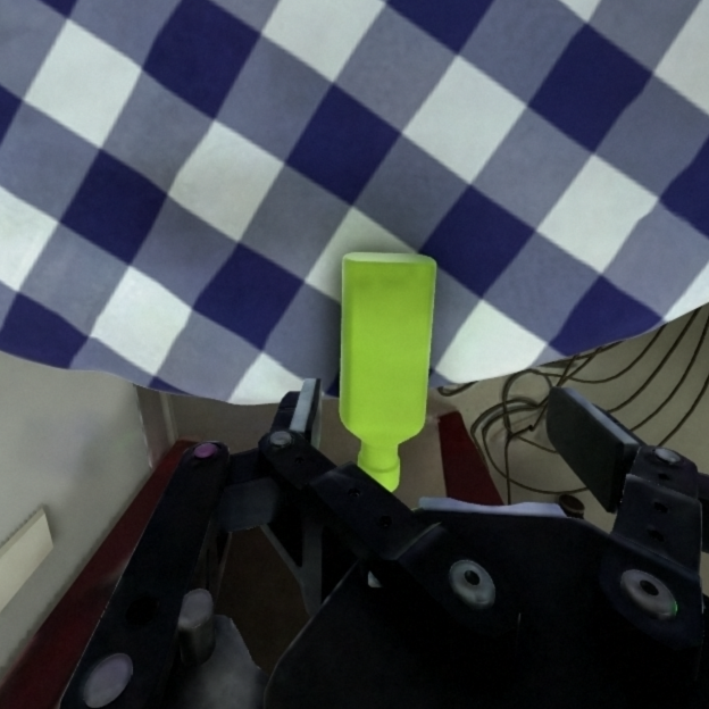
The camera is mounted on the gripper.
1. Depth estimate for the surface at (495, 463), please. Report lengths in centimetres.
approximately 114.7 cm
2. how far between the surface at (587, 513) and the green bottle at (377, 408)
Report lengths in centimetres.
approximately 124.8 cm
3. Is it more than 10 cm from the camera to the green bottle at (377, 408)?
yes
